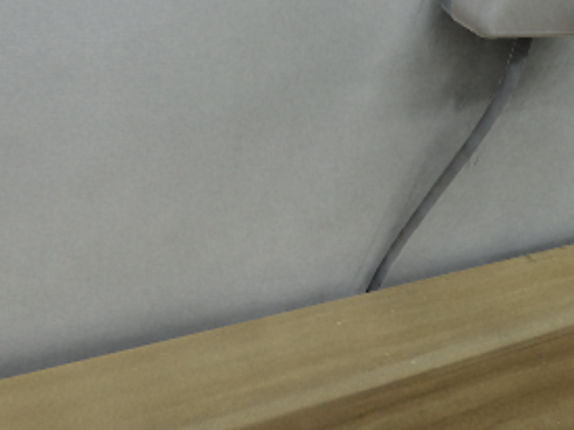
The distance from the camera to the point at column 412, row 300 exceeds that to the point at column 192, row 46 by 16.5 cm.
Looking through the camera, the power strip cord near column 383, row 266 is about 33.9 cm away.
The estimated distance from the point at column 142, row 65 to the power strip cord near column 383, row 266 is 21.4 cm.
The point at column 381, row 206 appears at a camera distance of 30.2 cm.
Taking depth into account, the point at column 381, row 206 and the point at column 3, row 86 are 20.7 cm apart.
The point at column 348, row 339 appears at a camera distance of 30.9 cm.
